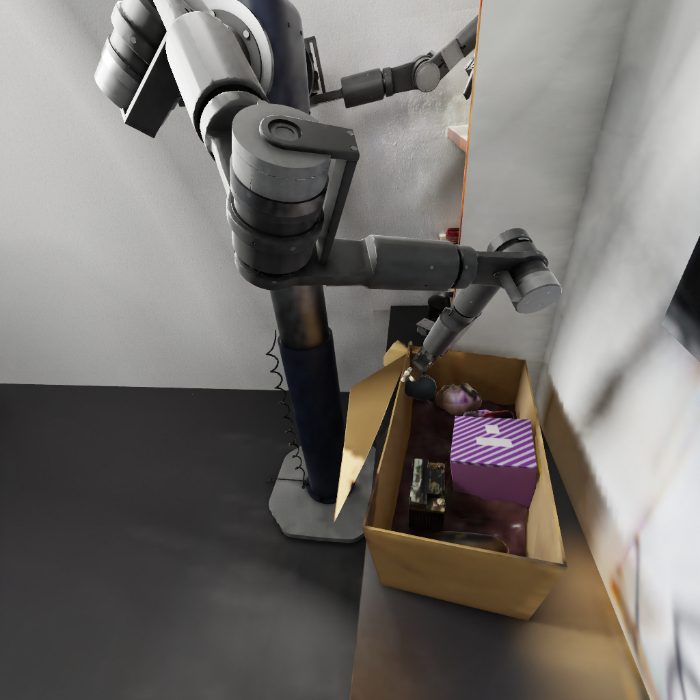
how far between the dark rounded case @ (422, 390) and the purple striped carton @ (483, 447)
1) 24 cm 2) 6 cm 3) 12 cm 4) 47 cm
1
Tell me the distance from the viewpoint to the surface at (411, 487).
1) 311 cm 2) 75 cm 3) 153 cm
2
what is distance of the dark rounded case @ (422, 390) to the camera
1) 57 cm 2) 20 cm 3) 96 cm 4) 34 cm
3
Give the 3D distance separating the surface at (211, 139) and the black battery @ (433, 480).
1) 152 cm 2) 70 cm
2
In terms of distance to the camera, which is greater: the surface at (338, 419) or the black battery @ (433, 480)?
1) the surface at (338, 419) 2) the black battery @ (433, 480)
1
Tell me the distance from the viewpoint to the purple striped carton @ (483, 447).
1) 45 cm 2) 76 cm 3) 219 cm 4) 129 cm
2
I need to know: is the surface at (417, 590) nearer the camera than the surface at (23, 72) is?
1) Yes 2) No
1
